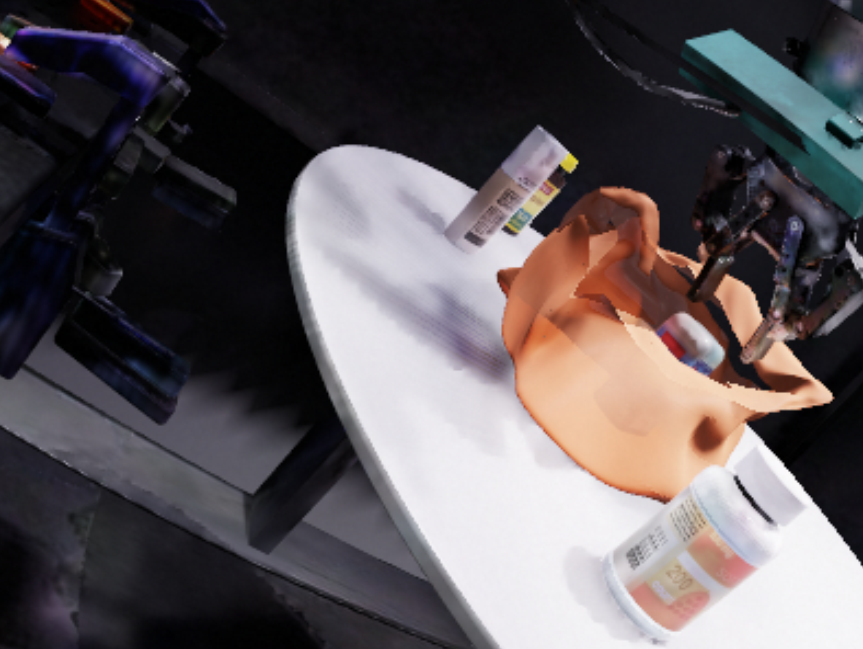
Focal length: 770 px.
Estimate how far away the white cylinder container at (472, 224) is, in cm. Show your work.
Actual size ≈ 7.2 cm
Edge pixels: (456, 247), (514, 182)
Size in pixels = √((514 − 456)² + (247 − 182)²) = 87 px
Distance = focal length × actual size ÷ size in pixels = 770 × 7.2 ÷ 87 = 63.7 cm
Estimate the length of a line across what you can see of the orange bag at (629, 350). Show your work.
Actual size ≈ 20.1 cm
Edge pixels: (534, 248), (729, 457)
Size in pixels = √((729 − 534)² + (457 − 248)²) = 286 px
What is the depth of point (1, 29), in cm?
30.0
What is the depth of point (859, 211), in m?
0.311
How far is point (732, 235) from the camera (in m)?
0.466
